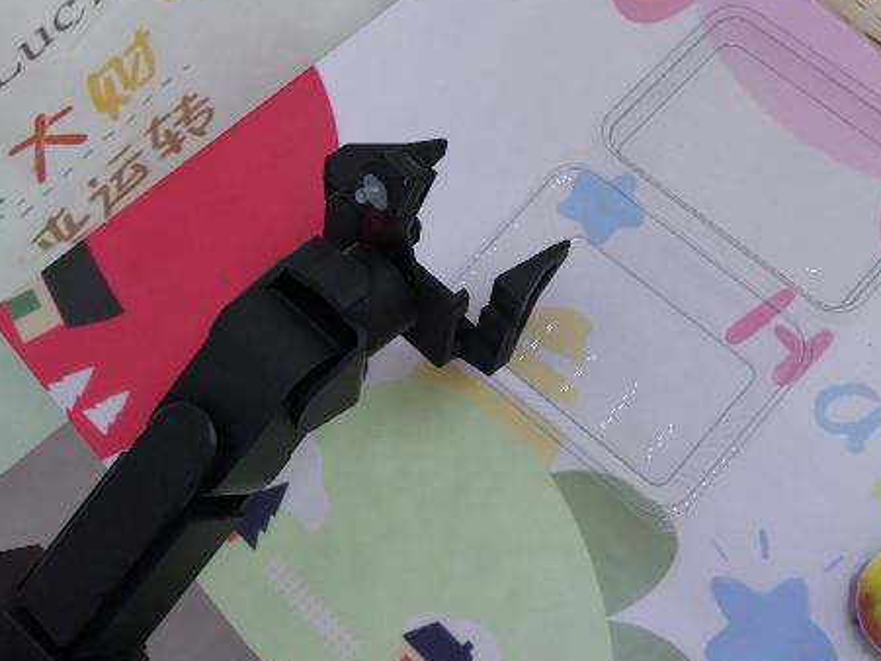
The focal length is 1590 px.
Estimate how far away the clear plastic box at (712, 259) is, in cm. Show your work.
Real size ≈ 21.3 cm
Endpoints: (584, 150), (825, 355)
Apparent size = √((825 - 584)² + (355 - 150)²) = 316 px
Distance from the camera = focal length · real size / apparent size = 1590 · 21.3 / 316 = 107.2 cm
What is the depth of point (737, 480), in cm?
104.2
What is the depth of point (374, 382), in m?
1.08
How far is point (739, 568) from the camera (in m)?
1.02
